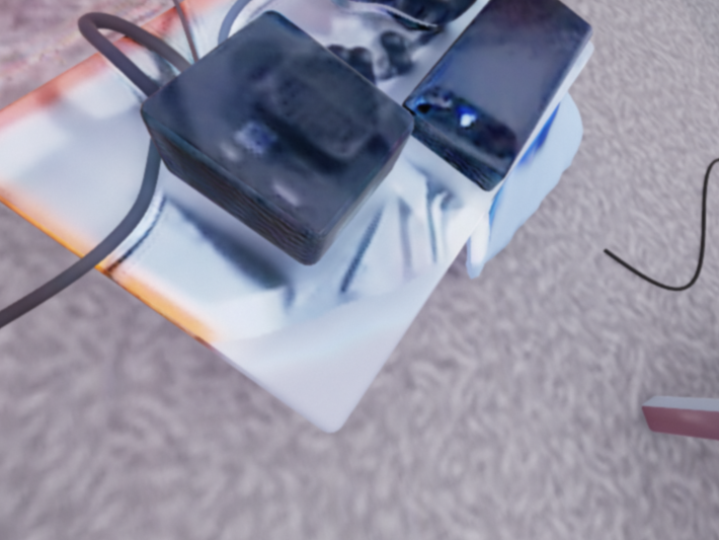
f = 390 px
Question: Between the black power adapter at 288,181 and the black power bank at 502,52, how far is it (m)?
Answer: ~0.157 m

Question: Determine the physical width of the black power bank. Use m.
Answer: The black power bank: about 0.063 m.

Question: Which is the far one, the black power adapter or the black power bank?
Answer: Looks like the black power bank.

